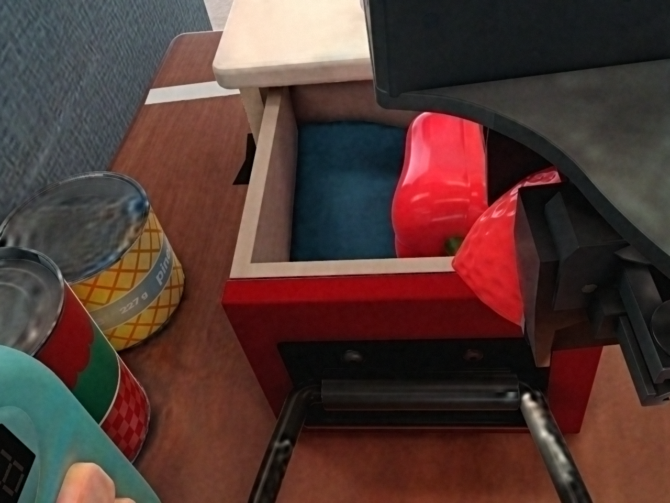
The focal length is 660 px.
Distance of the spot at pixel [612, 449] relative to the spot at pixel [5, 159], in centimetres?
28.2
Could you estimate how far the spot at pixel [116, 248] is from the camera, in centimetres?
26.7
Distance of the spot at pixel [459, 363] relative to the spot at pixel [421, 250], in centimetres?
4.0
